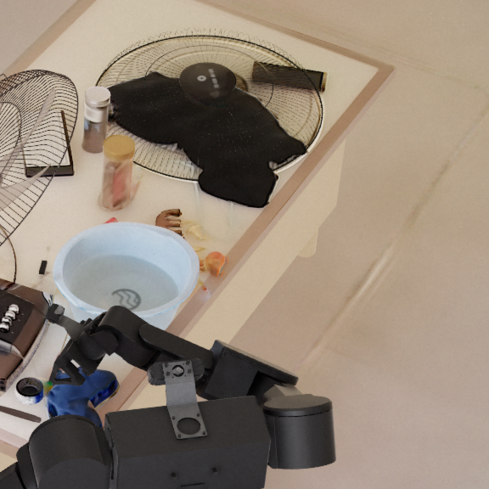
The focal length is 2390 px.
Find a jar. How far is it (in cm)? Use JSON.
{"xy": [117, 172], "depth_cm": 490.3}
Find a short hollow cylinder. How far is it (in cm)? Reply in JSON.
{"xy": [28, 390], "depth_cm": 454.6}
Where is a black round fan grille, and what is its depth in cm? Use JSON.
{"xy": [204, 82], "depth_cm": 517.8}
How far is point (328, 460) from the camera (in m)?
4.032
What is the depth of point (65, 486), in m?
3.957
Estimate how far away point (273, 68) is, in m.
5.344
